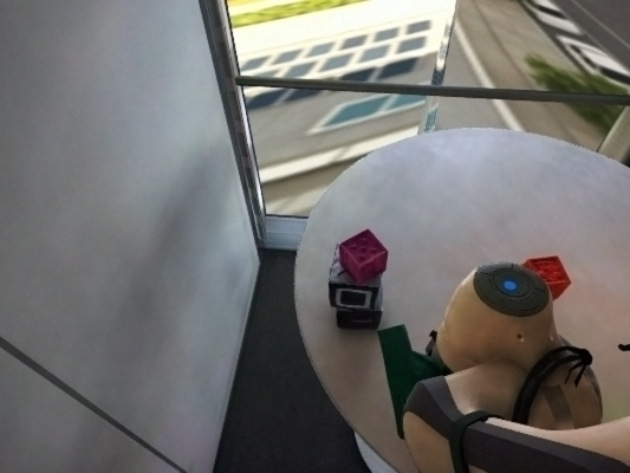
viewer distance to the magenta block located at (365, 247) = 66.9 cm
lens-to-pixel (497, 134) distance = 113.8 cm
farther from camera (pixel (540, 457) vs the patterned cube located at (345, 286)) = the patterned cube located at (345, 286)
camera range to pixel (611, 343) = 77.4 cm
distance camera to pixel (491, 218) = 96.4 cm
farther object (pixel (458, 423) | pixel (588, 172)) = pixel (588, 172)
